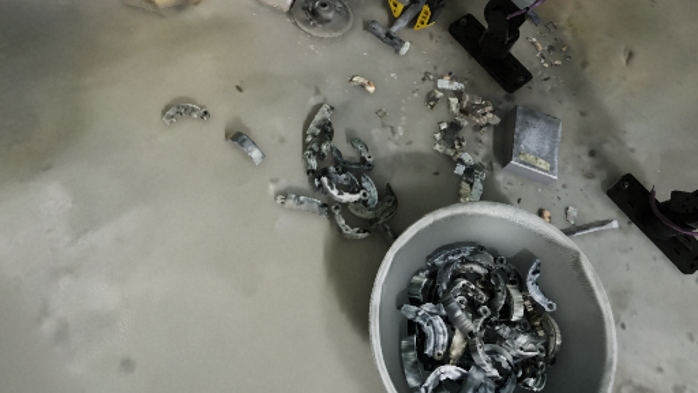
the grey metal block seen at <532, 127> ↔ the curved metal bracket seen at <340, 220> distance (centimeters): 41.0
more remote of the grey metal block seen at <532, 127> and the brake shoe seen at <554, 350>: grey metal block
the grey metal hammer seen at <378, 32> to the curved metal bracket seen at <340, 220> depth separation (centimeters): 13.8
point-to-point distance the spot at <559, 329>–the grey metal hammer seen at <378, 32> (centimeters): 62.8
